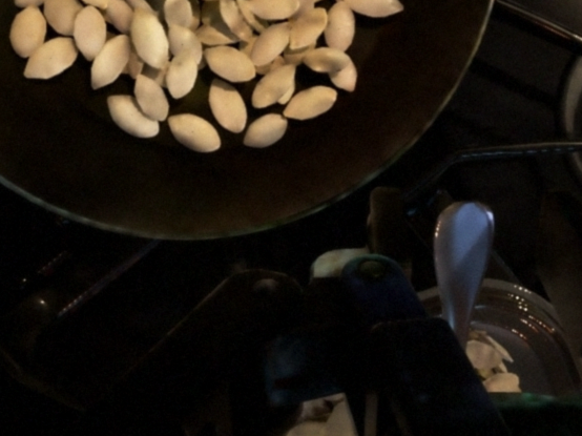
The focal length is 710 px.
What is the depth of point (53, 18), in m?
0.249
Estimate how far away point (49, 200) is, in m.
0.222
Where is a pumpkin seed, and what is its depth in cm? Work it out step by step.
Pixel: (127, 116)
Edges: (112, 95), (150, 137)
Span in pixels = sqrt((150 - 112)^2 + (137 - 95)^2) = 57 px
Actual span: about 2.0 cm
Depth = focal length * actual span / span in pixels = 710 * 2.0 / 57 = 24.9 cm
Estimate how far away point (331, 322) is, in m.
0.120
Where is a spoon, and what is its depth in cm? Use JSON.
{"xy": [460, 233], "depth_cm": 17.9}
